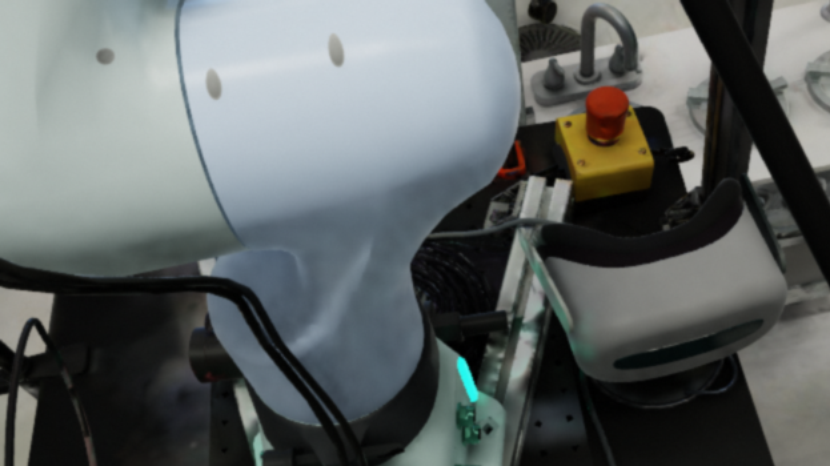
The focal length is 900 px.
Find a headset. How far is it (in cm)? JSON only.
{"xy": [673, 292], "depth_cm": 62.8}
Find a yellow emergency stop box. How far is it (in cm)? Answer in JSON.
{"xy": [610, 129], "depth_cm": 78.6}
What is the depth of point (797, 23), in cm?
132.4
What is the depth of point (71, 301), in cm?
84.0
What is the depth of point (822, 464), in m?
1.43
